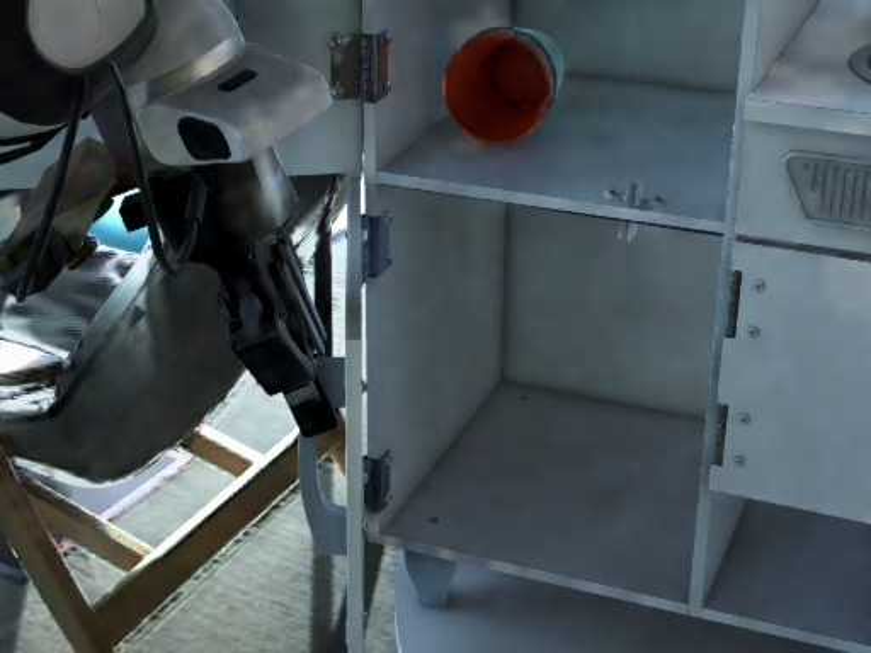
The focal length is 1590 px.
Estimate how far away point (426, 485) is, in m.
1.26
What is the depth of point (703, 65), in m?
1.24
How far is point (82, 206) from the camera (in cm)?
79.6
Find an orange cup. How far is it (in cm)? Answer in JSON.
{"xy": [507, 80], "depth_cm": 118.8}
